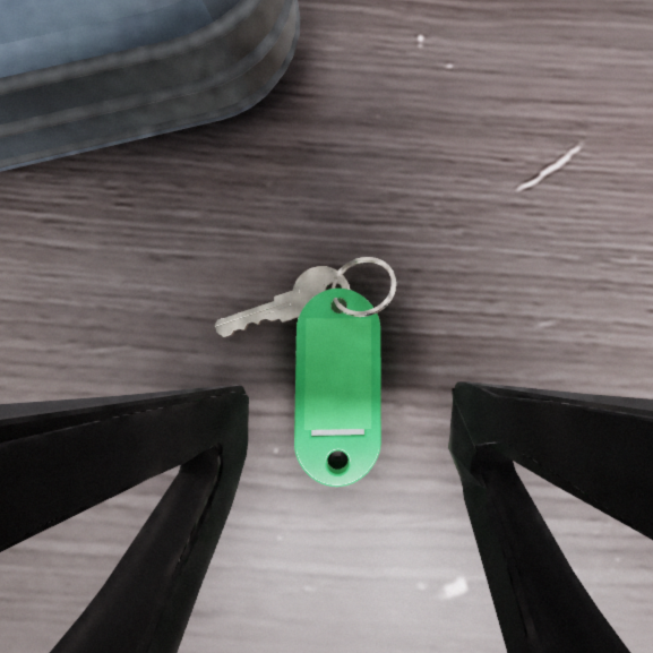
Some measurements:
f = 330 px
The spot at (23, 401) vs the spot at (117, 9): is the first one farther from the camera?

yes

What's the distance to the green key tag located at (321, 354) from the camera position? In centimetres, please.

8.8 centimetres

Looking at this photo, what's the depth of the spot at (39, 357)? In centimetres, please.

10.2 centimetres

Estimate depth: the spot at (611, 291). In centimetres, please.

8.5 centimetres

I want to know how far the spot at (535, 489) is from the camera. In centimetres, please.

8.8 centimetres

